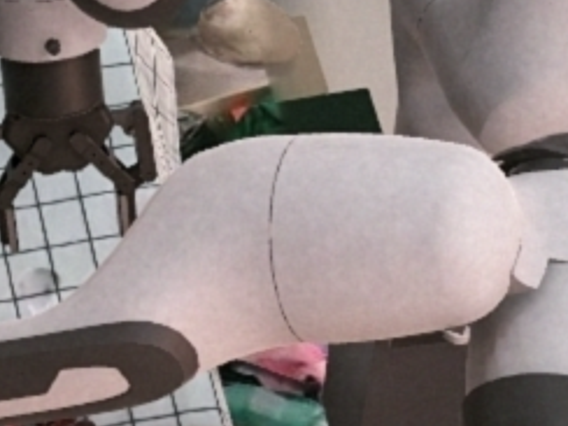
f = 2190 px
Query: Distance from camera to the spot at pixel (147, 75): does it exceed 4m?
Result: No.
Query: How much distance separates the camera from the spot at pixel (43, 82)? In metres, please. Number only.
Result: 1.59
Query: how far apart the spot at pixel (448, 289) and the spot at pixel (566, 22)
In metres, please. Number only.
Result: 0.56
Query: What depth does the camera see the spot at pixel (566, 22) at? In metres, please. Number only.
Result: 1.61
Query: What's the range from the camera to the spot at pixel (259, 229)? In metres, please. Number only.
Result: 1.10
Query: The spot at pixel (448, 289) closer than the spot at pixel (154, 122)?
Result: Yes.
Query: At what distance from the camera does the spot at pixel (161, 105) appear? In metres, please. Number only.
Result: 2.26
